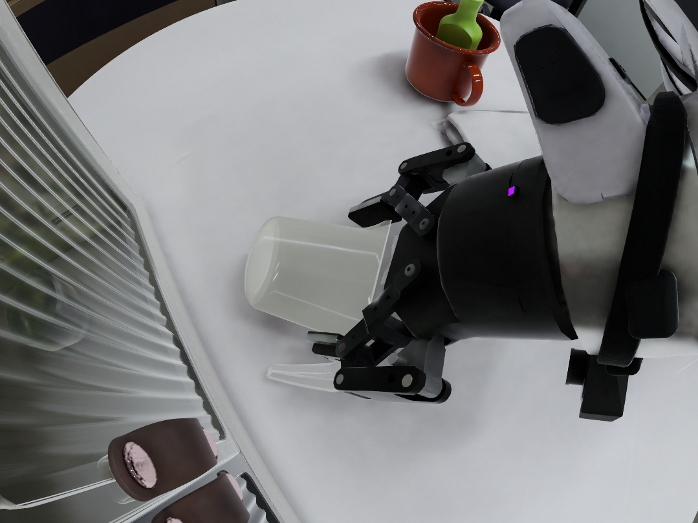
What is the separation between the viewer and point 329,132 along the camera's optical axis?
0.356 metres

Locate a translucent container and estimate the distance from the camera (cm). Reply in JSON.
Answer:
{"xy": [320, 277], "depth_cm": 22.8}

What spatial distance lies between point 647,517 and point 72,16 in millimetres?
1239

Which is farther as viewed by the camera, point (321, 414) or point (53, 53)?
point (53, 53)

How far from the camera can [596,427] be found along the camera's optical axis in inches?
10.86

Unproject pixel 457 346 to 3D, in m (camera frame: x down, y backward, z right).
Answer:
(0.068, -0.294, 0.087)

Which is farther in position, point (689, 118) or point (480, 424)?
point (480, 424)

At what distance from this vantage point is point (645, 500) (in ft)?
0.819

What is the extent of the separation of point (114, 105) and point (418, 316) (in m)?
0.406

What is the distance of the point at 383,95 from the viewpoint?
1.248ft

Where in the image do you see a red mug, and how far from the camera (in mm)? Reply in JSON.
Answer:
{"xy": [457, 64], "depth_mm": 328}

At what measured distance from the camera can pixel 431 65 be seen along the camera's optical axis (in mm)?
341

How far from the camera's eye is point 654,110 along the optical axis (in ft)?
0.253

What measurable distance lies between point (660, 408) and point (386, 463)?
29.7 centimetres

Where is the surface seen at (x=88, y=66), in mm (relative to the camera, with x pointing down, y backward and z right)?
(-482, -696, -626)

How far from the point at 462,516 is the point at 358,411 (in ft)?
0.404

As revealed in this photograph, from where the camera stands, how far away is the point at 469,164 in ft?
0.643

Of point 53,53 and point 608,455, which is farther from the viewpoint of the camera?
point 53,53

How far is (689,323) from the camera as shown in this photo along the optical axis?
0.245 ft
